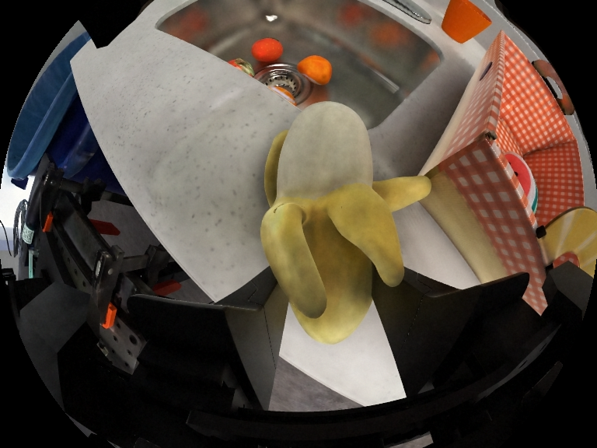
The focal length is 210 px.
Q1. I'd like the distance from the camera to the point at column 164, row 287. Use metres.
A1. Estimated at 0.281 metres.

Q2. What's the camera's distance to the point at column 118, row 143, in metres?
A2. Around 0.135 metres.

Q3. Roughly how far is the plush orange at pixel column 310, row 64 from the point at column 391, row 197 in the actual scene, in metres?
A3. Looks like 0.275 metres.

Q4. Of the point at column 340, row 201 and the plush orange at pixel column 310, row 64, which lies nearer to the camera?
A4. The point at column 340, row 201 is the nearer one.

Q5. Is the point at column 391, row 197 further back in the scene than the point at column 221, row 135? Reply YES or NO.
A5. NO

